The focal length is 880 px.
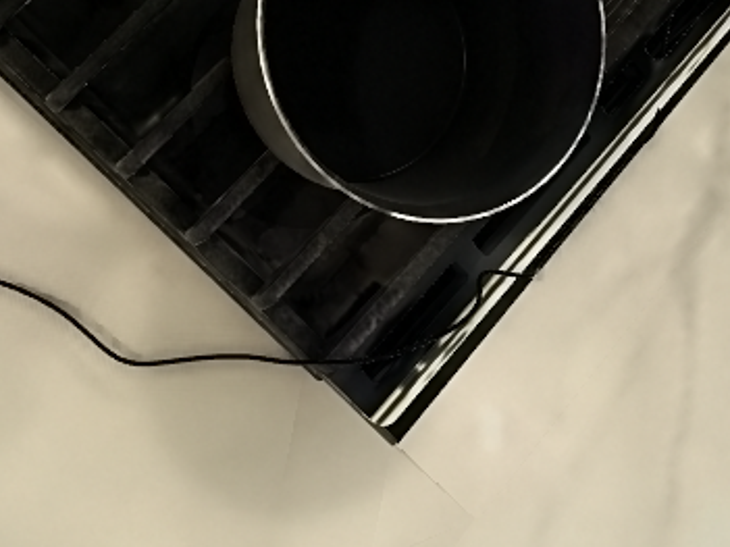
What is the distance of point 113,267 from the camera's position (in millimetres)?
549

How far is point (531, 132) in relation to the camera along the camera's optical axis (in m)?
0.500

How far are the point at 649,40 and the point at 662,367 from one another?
0.822 feet

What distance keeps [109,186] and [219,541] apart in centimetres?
24.5

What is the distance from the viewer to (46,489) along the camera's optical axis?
0.554 meters

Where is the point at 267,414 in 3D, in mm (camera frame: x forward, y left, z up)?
(600, 66, -93)

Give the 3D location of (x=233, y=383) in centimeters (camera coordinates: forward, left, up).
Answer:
(58.8, 8.7, -7.1)

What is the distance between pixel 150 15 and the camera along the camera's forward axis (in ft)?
1.666

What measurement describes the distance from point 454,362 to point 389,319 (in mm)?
320

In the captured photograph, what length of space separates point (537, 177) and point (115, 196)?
0.258 metres

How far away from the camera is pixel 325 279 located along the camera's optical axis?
63.2 centimetres

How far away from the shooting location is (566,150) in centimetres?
47.1

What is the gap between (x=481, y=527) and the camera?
0.671 m

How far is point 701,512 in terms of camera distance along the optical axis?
74.3 cm

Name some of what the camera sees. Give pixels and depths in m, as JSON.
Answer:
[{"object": "black pot", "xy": [412, 69], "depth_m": 0.568}]
